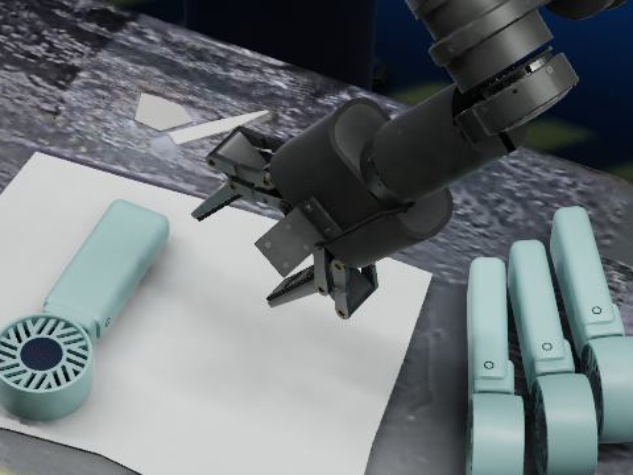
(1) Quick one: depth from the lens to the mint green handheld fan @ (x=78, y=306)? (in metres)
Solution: 1.60 meters.
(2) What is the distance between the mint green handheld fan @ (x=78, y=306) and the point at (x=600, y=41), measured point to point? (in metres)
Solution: 1.33 meters.
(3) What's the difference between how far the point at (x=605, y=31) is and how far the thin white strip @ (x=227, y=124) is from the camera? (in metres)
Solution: 1.08 meters.
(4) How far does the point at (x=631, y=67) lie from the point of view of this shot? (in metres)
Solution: 2.79 meters.
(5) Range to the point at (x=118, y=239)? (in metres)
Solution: 1.64 meters.
